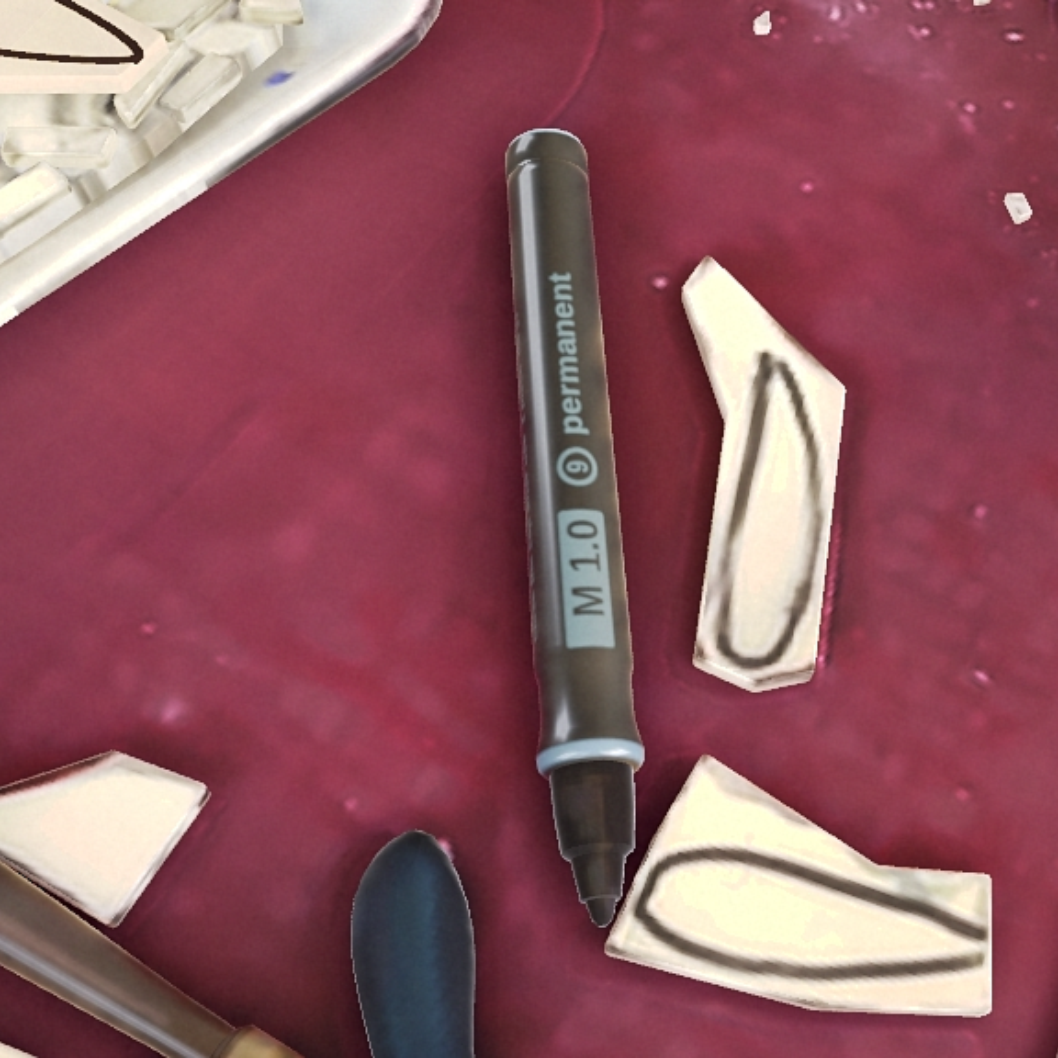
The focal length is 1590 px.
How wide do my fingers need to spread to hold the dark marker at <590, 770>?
Edge to edge, the dark marker at <590, 770> spans 14 millimetres.
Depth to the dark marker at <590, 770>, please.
Relative to the camera, the dark marker at <590, 770> sits at a depth of 225 millimetres.
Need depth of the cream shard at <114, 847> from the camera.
The depth at the cream shard at <114, 847> is 224 millimetres.
